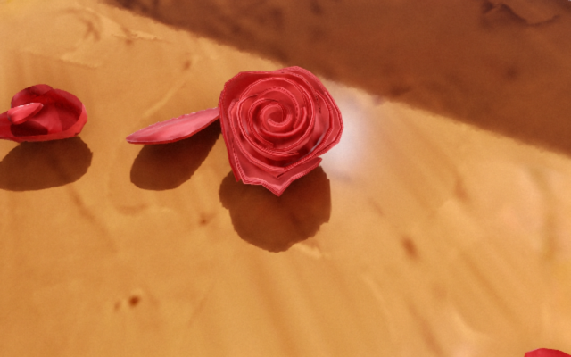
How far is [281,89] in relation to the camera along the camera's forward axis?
8.6 centimetres

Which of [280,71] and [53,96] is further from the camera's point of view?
[53,96]

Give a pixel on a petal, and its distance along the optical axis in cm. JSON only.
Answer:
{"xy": [161, 136], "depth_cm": 10.1}

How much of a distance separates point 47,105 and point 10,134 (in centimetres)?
1.4

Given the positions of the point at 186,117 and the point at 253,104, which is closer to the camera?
the point at 253,104

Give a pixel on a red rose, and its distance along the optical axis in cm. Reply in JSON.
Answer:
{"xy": [261, 120], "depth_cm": 8.7}

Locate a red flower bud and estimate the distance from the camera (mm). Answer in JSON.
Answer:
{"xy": [58, 111], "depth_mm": 111}

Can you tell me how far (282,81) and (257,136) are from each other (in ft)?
0.05

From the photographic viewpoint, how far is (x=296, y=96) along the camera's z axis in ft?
0.30

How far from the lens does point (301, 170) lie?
8.9 centimetres

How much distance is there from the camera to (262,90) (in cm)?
9.2

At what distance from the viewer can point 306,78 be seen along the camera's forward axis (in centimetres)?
9.3

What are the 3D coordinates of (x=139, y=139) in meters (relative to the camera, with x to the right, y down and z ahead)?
(-0.042, -0.011, 0.101)

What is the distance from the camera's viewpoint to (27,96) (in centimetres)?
11.4

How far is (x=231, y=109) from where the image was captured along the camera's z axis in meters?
0.09

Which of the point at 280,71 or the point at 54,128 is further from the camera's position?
the point at 54,128

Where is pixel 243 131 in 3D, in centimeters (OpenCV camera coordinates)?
(-1.1, -1.2, 8.6)

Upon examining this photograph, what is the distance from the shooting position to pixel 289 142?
90 mm
